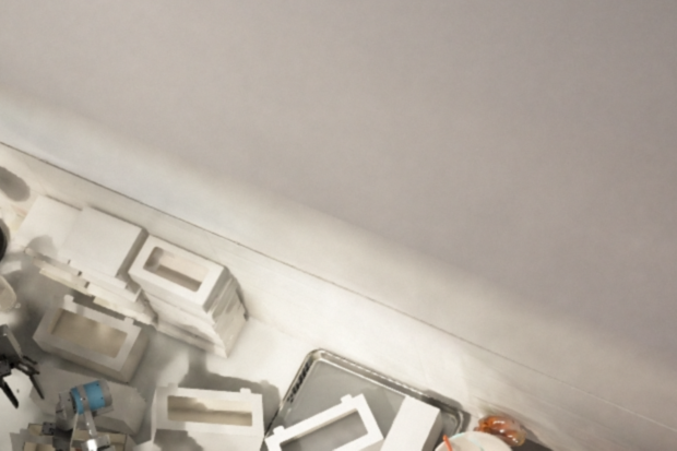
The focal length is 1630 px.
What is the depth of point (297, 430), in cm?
380.2
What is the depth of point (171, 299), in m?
3.841
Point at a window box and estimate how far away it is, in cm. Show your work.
Pixel: (206, 277)
Edges: (137, 255), (219, 292)
Apparent span = sqrt((219 - 137)**2 + (292 - 255)**2) = 90 px
Actual span ~ 21.3 cm
Distance from the camera = focal length * actual span / apparent span = 1630 * 21.3 / 90 = 385.8 cm
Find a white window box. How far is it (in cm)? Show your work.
Pixel: (107, 353)
Edges: (42, 317), (142, 355)
Apparent span = sqrt((142 - 42)**2 + (355 - 317)**2) = 107 px
Actual span ~ 26.9 cm
Distance from the camera = focal length * actual span / apparent span = 1630 * 26.9 / 107 = 409.8 cm
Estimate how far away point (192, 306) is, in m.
3.786
